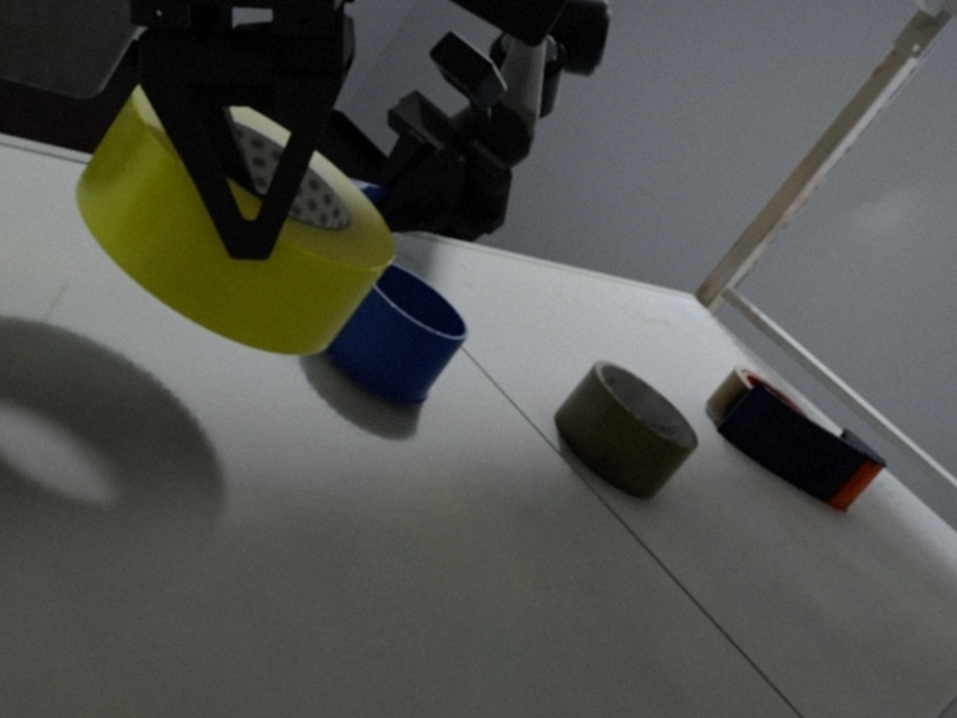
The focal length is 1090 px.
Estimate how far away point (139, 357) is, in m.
0.49
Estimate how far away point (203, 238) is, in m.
0.40
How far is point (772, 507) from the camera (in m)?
0.88
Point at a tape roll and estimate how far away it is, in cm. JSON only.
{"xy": [616, 445], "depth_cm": 70.2}
